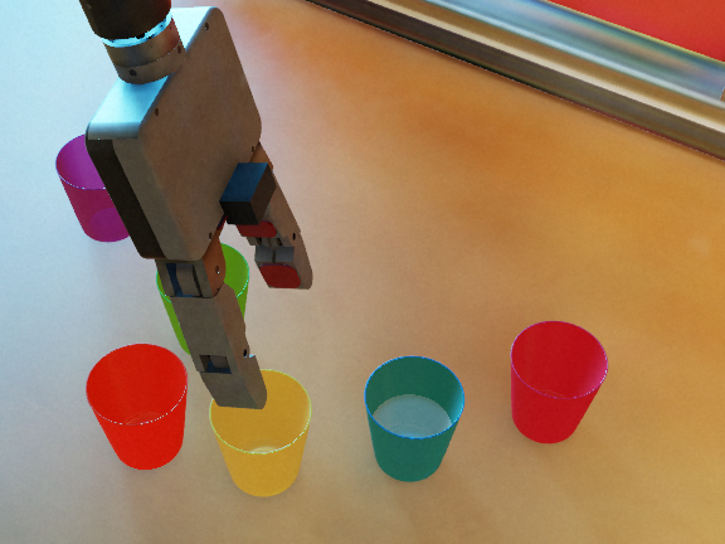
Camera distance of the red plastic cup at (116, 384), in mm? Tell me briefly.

Roughly 939 millimeters from the viewpoint.

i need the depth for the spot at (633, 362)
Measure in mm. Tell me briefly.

The camera is 1029 millimeters from the spot at (633, 362).

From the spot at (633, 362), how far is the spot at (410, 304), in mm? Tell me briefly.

Best guess: 206 millimeters.

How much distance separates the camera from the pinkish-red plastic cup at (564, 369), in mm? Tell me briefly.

The depth is 980 millimeters.

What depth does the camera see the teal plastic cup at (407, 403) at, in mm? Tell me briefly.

Its depth is about 945 millimeters.

